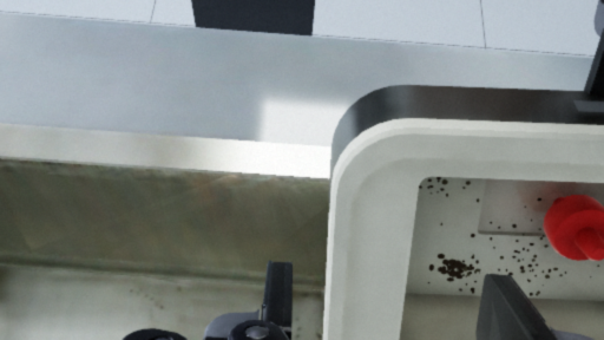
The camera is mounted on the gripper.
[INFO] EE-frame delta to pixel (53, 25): Left: 182 mm, up: 70 mm and forward: 232 mm.
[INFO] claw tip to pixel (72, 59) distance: 276 mm.
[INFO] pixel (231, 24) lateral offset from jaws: Left: 92 mm.
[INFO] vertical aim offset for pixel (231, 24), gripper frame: Up: 67 mm.
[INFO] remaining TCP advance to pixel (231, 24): 429 mm.
